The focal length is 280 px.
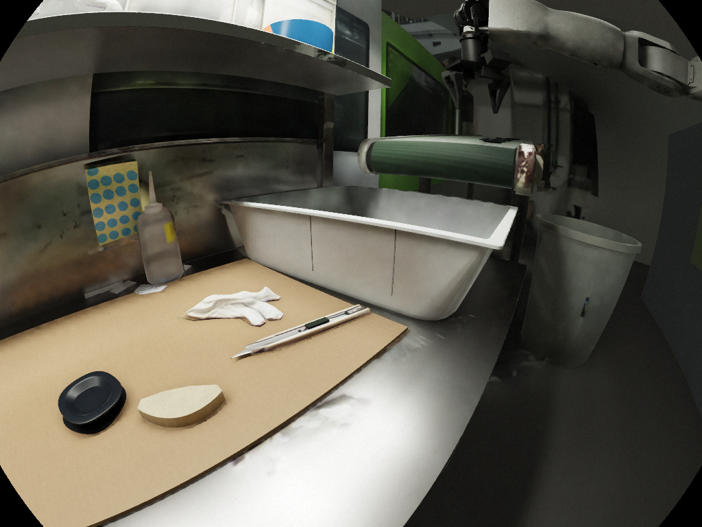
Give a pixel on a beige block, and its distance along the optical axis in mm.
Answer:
(168, 405), 153 mm

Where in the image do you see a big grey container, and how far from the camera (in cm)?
(557,314), 112.4 cm

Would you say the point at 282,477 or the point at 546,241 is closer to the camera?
the point at 282,477

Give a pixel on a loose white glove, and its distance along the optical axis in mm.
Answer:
[247, 303], 315 mm

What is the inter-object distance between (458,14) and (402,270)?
542mm

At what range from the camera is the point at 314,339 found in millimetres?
265

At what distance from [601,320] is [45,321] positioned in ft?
6.212

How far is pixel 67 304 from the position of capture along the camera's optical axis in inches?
10.92

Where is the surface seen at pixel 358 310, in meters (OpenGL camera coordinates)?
(0.008, -0.052, -0.307)

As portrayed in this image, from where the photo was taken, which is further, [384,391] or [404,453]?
[384,391]

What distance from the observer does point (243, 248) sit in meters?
0.550

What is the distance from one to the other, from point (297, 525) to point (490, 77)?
2.216 ft

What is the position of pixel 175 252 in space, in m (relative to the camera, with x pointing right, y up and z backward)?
(-0.271, 0.017, -0.372)

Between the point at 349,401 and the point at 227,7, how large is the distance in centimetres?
65.8

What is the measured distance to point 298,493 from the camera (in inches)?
4.73

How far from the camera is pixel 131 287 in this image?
1.166 ft

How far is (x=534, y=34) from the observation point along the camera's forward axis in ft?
1.015

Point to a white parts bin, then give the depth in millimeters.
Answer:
[421, 239], 275 millimeters

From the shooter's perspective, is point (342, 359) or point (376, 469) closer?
point (376, 469)

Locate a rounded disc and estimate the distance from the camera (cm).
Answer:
(103,396), 14.3 cm

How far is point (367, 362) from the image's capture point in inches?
9.36

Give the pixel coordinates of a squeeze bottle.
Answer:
[155, 230]

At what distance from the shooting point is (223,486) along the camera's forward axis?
0.117 metres
